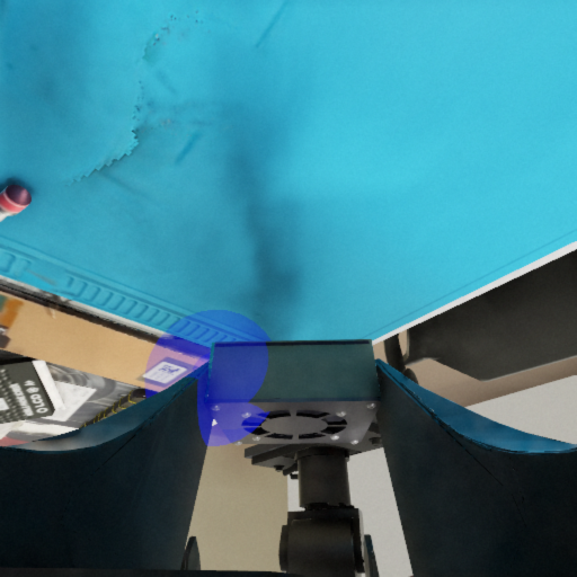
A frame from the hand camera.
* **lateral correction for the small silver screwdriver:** 4.4 inches to the left.
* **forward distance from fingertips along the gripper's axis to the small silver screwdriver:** 1.6 inches.
